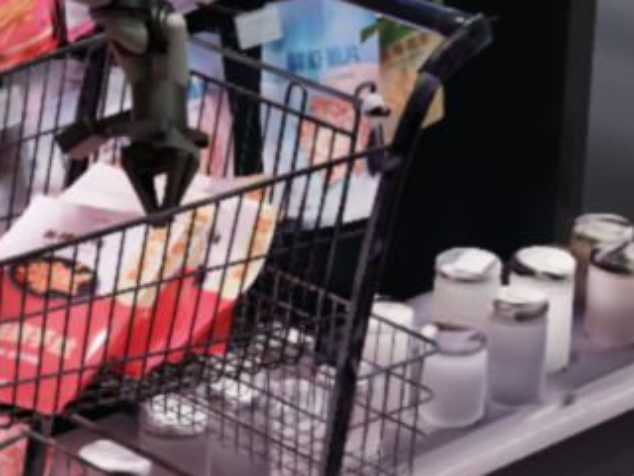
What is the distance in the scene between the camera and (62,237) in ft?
12.152

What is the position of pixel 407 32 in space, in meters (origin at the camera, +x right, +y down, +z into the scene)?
(0.118, -0.269, 4.867)

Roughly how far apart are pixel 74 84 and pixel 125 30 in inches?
30.62

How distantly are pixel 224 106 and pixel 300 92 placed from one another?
146 mm

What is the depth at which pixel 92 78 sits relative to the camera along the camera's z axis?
3.994 m

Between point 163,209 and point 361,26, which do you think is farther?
point 361,26

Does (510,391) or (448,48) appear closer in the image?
(448,48)

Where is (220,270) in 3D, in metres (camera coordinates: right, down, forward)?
(-0.098, 0.033, 3.770)

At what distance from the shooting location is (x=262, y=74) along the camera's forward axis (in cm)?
468.9

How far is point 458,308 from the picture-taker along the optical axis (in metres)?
4.924

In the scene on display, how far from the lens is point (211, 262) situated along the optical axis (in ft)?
12.411

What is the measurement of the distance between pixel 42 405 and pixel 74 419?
50.0cm

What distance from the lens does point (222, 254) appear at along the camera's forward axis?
3.786 meters

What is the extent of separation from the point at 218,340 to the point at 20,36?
682 millimetres

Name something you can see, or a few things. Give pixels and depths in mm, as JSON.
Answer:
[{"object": "jar", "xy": [516, 356], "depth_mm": 4932}, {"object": "black wire shopping cart", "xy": [464, 34], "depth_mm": 3702}]

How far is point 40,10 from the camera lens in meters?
4.214

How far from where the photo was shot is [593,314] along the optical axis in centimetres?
517.5
